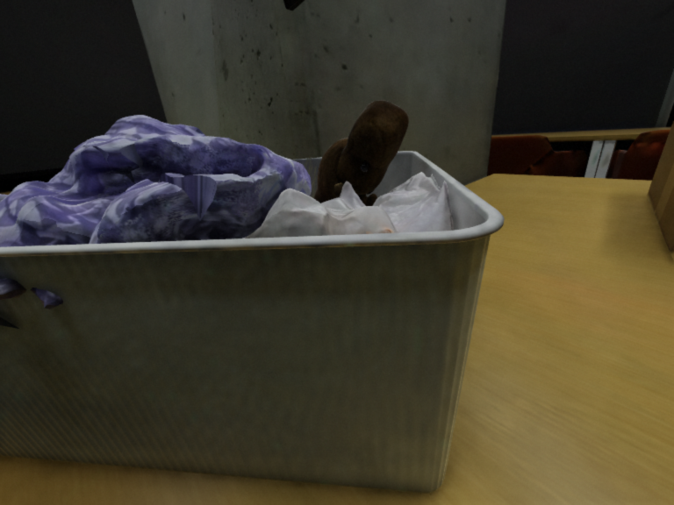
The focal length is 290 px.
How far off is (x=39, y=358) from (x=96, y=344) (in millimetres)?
41

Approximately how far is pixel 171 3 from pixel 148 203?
0.794 m

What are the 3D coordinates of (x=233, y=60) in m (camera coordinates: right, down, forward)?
(-0.189, -0.353, 0.534)

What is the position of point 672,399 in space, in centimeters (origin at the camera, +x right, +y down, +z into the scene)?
(23.7, 10.4, 20.6)

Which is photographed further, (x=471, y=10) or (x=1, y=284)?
(x=471, y=10)

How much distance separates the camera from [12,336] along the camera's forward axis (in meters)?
0.146

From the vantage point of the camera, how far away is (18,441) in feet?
0.646

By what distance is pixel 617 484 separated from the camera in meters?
0.163

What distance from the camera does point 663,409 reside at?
7.84 inches

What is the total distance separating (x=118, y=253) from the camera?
4.51 inches

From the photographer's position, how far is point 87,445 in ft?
0.617

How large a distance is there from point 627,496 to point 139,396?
0.882 feet

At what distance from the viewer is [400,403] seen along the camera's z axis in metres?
0.134

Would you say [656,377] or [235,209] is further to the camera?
[656,377]

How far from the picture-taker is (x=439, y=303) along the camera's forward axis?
10.7 cm

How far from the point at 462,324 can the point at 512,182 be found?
904 mm

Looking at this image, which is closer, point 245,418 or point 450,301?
point 450,301
